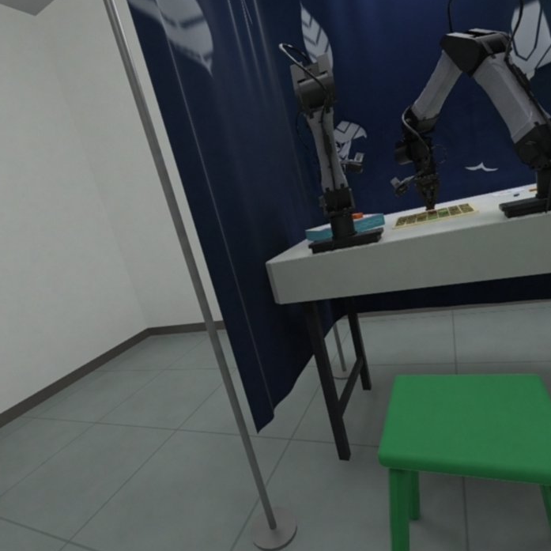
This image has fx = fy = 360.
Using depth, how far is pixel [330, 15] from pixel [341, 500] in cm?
approximately 166.0 cm
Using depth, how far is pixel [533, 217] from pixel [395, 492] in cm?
approximately 62.8 cm
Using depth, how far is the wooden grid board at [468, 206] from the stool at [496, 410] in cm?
approximately 66.9 cm
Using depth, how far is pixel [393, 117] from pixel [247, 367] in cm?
approximately 106.6 cm
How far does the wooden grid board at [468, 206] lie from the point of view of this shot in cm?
approximately 112.3 cm
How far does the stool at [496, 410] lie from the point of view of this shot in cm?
approximately 65.4 cm
